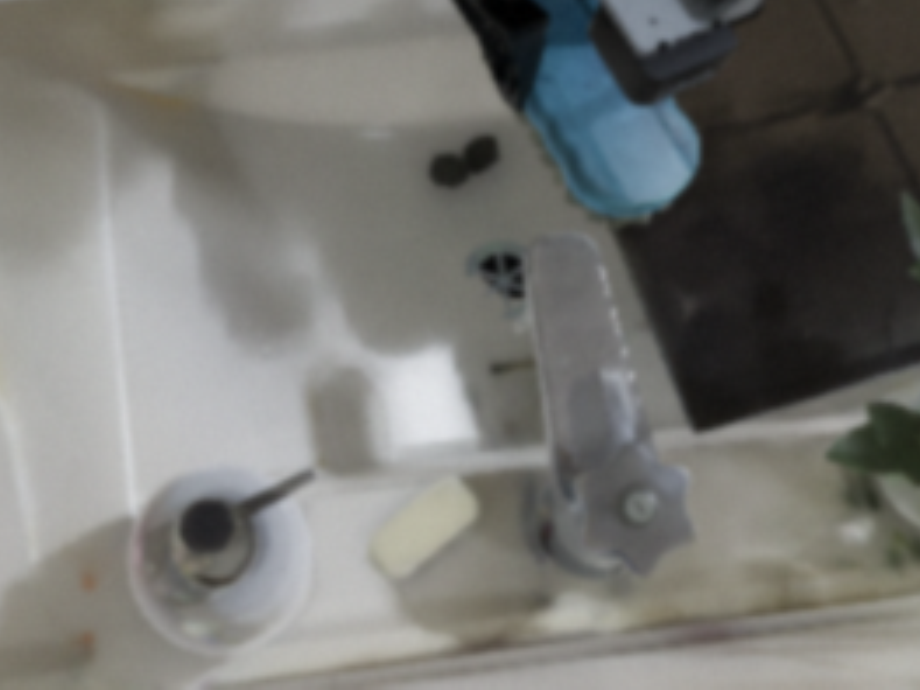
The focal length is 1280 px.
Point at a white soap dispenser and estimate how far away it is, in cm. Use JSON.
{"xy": [239, 555], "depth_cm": 45.3}
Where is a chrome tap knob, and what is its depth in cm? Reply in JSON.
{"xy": [645, 523], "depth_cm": 48.6}
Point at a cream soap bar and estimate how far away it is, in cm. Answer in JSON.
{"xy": [390, 541], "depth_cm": 56.4}
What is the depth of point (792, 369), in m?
0.586
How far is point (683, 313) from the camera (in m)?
0.594
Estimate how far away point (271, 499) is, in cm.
42.3
